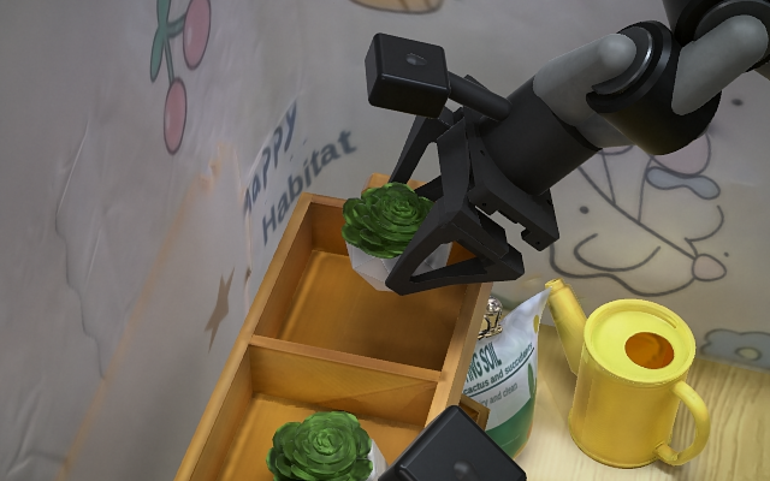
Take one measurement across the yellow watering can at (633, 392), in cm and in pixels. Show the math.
Actual span ~ 14.9 cm
Edges: (617, 300), (646, 465)
Span in the image = sqrt((646 - 617)**2 + (465 - 300)**2) = 168 px
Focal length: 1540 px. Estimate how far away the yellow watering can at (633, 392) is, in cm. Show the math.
Distance = focal length * actual span / span in the image = 1540 * 14.9 / 168 = 136.6 cm
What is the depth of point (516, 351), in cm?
127.3
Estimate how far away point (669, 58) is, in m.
0.792
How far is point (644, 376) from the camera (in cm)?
128.6
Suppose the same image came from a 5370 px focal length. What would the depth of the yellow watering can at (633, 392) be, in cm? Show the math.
Distance = focal length * actual span / span in the image = 5370 * 14.9 / 168 = 476.3 cm
